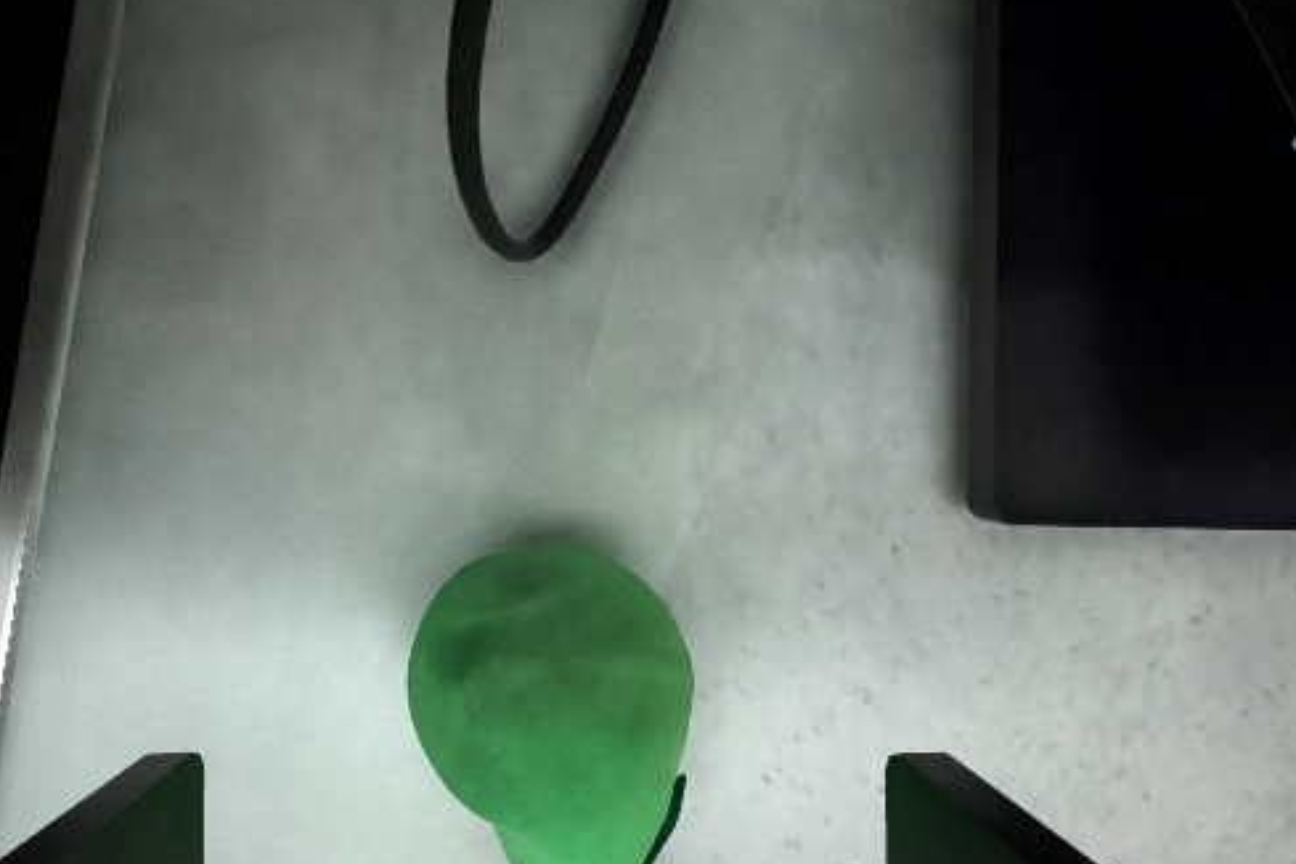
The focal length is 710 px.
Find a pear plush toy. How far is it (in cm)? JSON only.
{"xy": [544, 677], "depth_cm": 12.4}
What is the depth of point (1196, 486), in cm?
17.2
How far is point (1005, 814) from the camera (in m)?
0.066
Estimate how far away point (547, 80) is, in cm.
18.9
